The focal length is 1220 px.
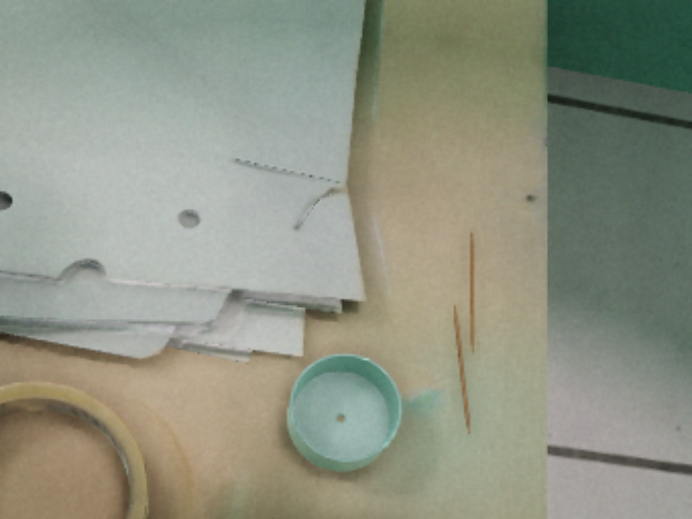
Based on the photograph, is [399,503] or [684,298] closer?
[399,503]

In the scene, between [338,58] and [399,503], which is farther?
[338,58]

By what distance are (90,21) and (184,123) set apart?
6.7cm

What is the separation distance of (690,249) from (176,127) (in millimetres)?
507

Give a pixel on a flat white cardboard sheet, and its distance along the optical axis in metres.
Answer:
(72,39), 0.579 metres

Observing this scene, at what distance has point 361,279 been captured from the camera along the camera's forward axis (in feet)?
1.833

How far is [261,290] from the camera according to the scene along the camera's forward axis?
0.546 metres

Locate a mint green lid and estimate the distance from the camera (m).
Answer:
[342, 448], 0.537 m

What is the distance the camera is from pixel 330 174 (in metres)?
0.579

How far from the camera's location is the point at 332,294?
553 millimetres

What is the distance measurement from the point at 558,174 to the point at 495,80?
33.1 centimetres

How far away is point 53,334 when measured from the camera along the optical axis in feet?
1.751

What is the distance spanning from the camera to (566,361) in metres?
0.884

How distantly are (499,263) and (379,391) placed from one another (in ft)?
0.297

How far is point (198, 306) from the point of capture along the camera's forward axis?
541mm

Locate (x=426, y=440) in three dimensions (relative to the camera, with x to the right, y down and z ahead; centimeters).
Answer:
(3.6, 8.1, 54.6)

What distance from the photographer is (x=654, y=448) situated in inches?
34.09

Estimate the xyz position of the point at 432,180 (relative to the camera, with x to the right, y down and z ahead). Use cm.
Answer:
(4.3, -3.9, 60.0)
